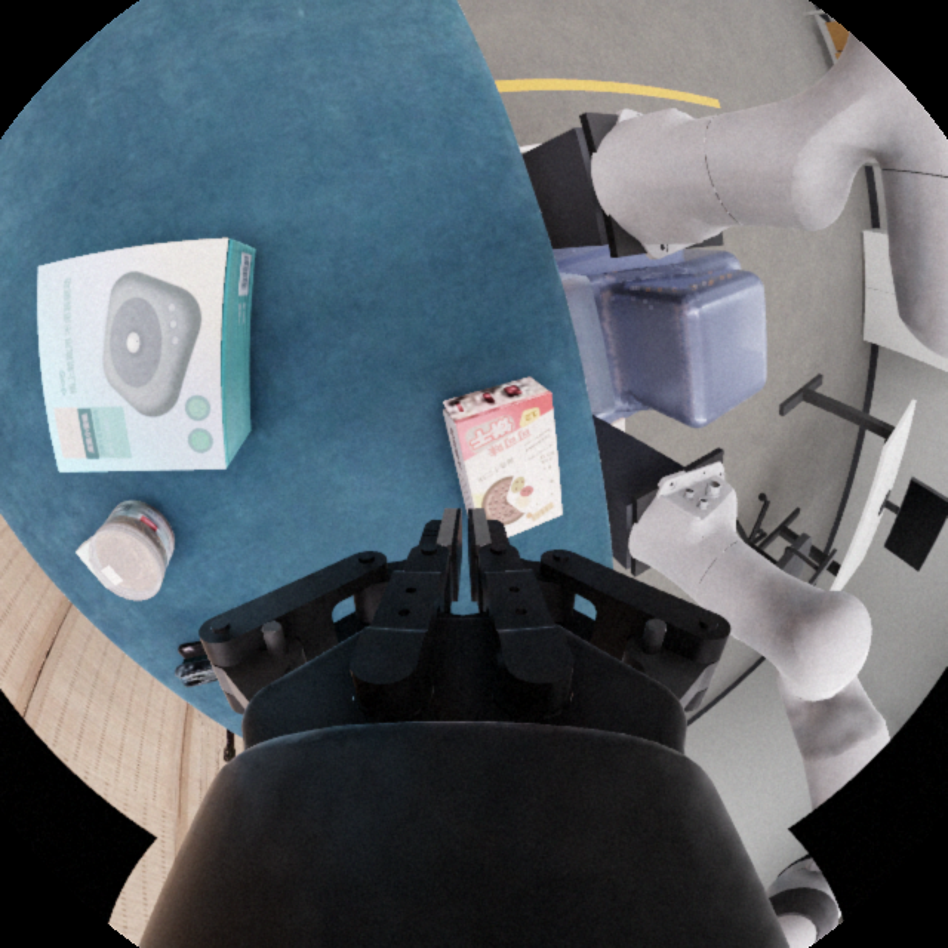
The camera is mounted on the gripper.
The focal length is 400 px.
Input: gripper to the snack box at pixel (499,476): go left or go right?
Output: right
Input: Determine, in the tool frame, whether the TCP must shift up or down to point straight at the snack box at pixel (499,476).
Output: down
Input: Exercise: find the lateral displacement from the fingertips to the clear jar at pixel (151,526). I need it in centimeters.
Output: left: 30.6 cm
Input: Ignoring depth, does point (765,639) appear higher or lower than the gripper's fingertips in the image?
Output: lower
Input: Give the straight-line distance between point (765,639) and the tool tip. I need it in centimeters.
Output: 41.9 cm
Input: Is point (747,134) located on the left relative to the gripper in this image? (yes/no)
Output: no
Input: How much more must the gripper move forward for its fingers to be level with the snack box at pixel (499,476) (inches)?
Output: 9.3 in
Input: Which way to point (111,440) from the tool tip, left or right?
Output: left
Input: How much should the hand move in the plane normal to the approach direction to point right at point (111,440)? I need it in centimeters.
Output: left: 26.8 cm, up: 3.4 cm
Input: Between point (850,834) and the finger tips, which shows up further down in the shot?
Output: point (850,834)
